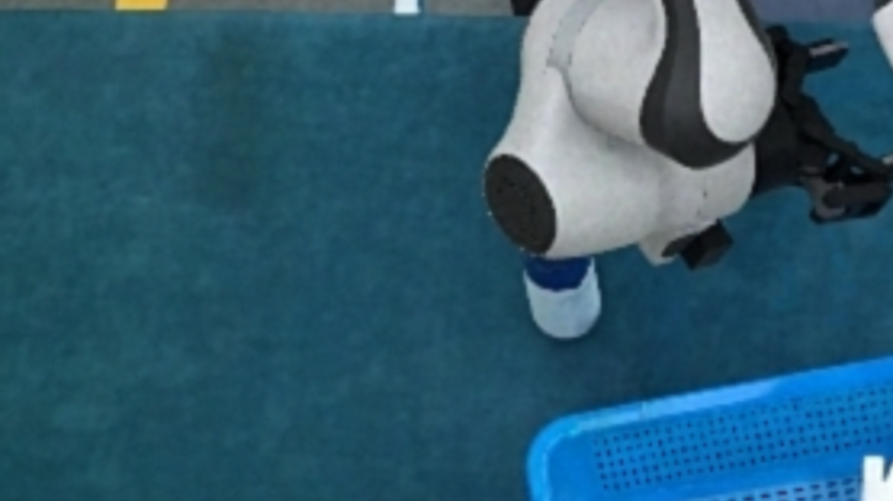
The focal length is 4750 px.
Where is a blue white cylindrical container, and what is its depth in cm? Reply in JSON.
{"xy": [579, 309], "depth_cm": 340.4}
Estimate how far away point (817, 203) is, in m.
3.19
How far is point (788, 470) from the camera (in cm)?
340.1
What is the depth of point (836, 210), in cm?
319.3
